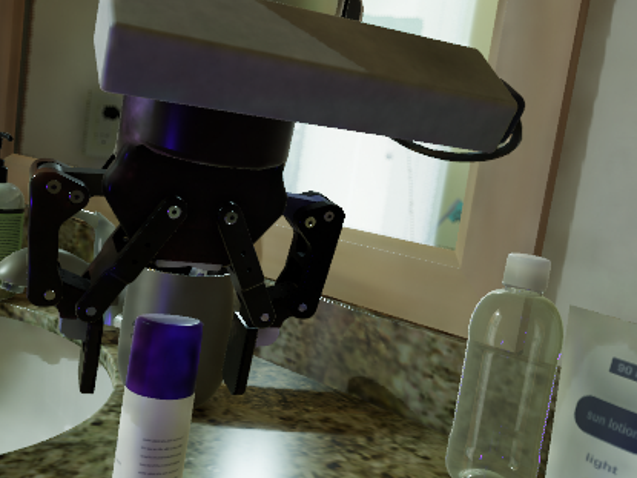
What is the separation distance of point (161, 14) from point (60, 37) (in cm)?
79.1

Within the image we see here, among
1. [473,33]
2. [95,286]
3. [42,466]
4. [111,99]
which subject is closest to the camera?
[95,286]

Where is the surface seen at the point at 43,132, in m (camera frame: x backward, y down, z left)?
(-0.908, -0.148, 0.384)

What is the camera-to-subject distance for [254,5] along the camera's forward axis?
20.5 centimetres

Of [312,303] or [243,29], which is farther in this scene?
[312,303]

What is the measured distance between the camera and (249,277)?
303 mm

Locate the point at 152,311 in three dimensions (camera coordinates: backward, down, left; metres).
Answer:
(-0.475, 0.052, 0.120)

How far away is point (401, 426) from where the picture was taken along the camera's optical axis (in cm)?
54.6

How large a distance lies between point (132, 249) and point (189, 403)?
0.091 meters

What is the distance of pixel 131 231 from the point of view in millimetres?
283

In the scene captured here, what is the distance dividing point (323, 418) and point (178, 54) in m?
0.410

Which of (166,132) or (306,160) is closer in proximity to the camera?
(166,132)

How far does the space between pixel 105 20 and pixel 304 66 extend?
0.186 feet

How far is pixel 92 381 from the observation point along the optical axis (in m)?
0.298

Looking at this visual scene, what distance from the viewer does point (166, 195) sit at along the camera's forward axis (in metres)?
0.282

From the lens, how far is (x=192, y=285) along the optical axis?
47.6 centimetres

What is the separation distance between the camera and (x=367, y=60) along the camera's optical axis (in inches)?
8.18
